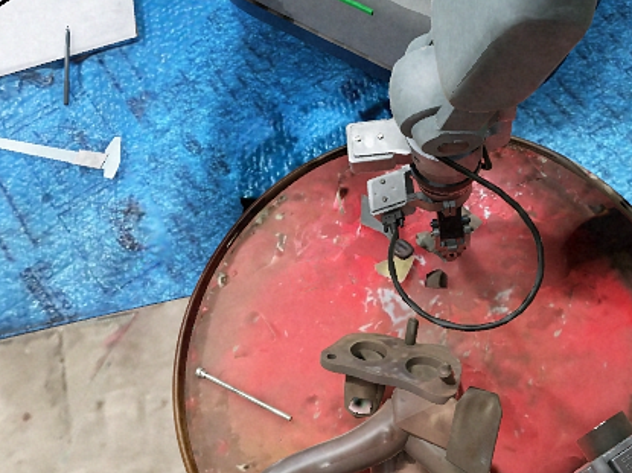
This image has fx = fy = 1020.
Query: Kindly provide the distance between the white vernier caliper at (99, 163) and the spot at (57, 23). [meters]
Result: 0.24
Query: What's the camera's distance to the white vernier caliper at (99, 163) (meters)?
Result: 1.50
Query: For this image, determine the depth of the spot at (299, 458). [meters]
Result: 1.00
